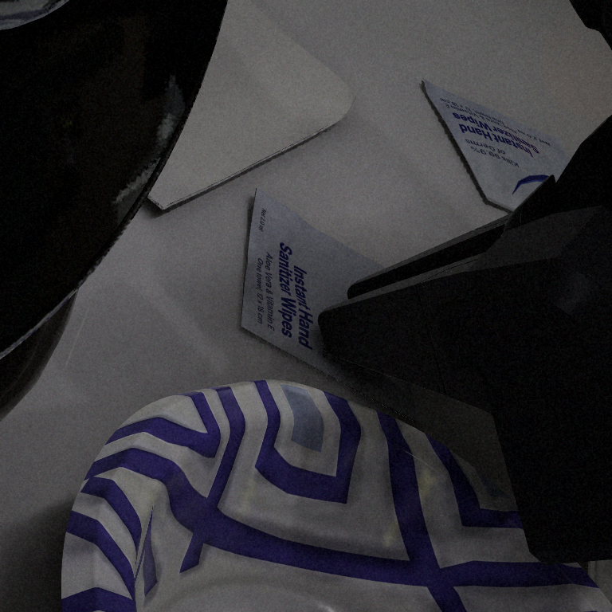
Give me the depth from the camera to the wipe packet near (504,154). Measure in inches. About 24.3 in.
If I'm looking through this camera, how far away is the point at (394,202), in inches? About 21.8 in.
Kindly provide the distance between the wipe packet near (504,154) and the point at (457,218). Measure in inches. About 2.1 in.
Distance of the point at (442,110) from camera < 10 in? Nope.
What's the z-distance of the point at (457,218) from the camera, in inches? About 22.5 in.
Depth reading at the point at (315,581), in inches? About 15.8 in.
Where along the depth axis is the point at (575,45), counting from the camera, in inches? About 28.9 in.
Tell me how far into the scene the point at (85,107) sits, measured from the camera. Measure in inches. About 8.2 in.
